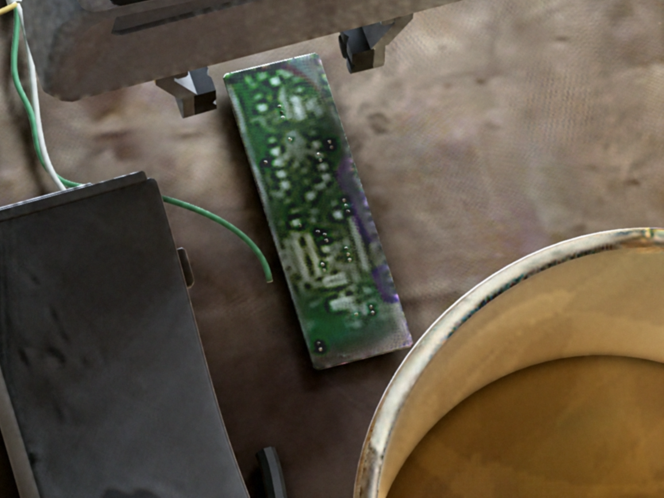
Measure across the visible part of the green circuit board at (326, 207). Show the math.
Physical size ≈ 4.2 cm
Edges: (269, 225), (365, 195)
Size in pixels = √((365 - 269)² + (225 - 195)²) = 101 px
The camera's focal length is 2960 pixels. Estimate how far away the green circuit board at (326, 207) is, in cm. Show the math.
Depth = focal length × physical size / size in pixels = 2960 × 4.2 / 101 = 123.1 cm
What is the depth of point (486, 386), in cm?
112.6
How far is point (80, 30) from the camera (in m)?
1.113
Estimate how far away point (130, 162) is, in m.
1.240
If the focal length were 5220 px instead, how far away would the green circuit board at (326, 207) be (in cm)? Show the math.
Depth = focal length × physical size / size in pixels = 5220 × 4.2 / 101 = 217.1 cm
